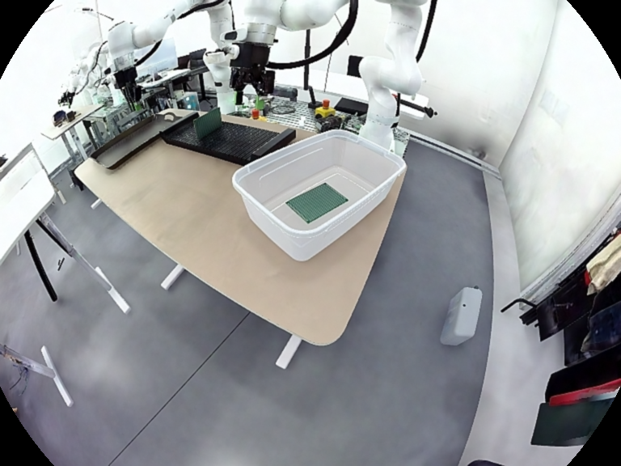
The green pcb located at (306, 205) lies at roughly 20 inches from the camera.
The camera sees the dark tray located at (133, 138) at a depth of 30 inches.
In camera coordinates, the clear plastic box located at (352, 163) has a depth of 23 inches.
